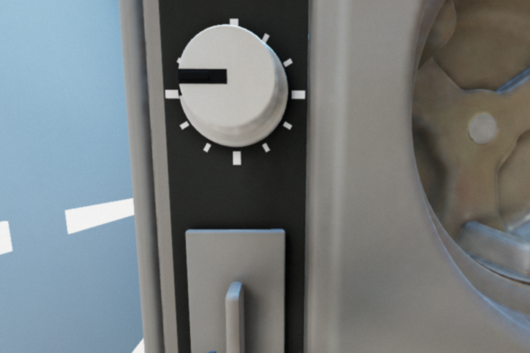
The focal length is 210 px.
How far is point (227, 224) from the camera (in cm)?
11.0
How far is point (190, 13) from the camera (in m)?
0.099
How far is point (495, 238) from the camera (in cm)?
18.1
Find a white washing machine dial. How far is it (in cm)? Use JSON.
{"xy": [218, 90], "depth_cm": 8.5}
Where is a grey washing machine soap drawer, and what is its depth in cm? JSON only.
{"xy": [251, 351], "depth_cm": 11.3}
